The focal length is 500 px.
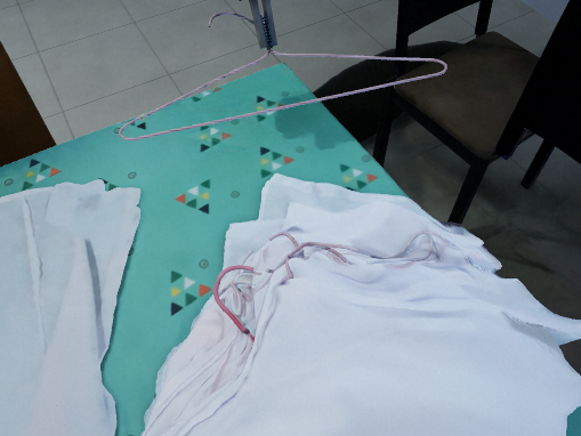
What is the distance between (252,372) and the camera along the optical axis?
46.0 centimetres

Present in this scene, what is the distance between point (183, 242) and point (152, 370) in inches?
7.17

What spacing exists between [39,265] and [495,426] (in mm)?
598

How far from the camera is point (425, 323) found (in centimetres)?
49.2

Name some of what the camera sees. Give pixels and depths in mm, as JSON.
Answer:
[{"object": "white shirts", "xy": [312, 418], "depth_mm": 437}, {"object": "chair", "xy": [467, 120], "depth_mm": 1391}]

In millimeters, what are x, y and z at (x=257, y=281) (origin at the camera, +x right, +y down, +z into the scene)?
(-37, 69, 564)

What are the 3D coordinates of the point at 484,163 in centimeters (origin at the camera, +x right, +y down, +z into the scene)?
(52.4, -14.8, 135.7)

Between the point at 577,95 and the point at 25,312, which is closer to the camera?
the point at 25,312

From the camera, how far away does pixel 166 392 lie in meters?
0.549

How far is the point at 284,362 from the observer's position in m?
0.460

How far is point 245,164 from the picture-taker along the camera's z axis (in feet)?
2.682

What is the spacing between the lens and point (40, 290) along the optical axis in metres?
0.687

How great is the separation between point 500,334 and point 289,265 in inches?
8.39

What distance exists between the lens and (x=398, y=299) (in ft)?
1.739

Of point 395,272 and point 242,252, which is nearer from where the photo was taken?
point 395,272

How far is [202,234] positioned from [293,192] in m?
0.150

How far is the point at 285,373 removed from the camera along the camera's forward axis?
17.95 inches

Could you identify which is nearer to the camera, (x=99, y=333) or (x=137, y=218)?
(x=99, y=333)
